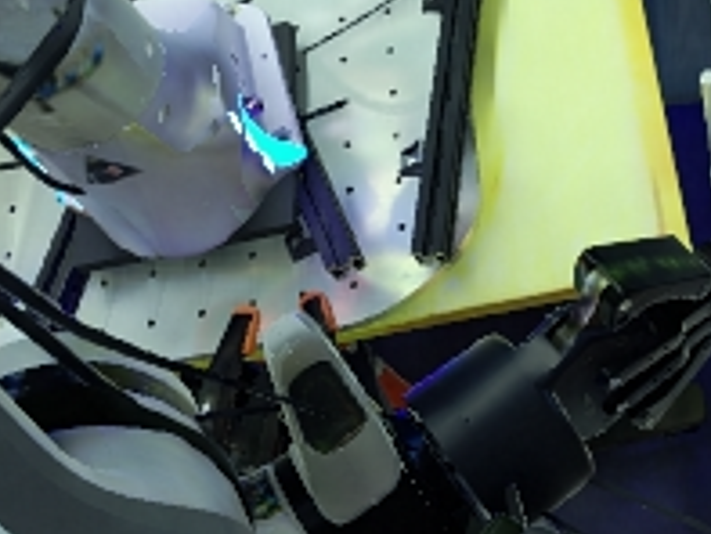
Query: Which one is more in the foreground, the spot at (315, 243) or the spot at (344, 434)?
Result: The spot at (344, 434) is nearer the lens.
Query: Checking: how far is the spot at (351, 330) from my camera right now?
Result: 0.865 metres or so.
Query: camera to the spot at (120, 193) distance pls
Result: Its depth is about 0.822 metres.
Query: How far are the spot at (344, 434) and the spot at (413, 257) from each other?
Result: That's roughly 0.445 metres.
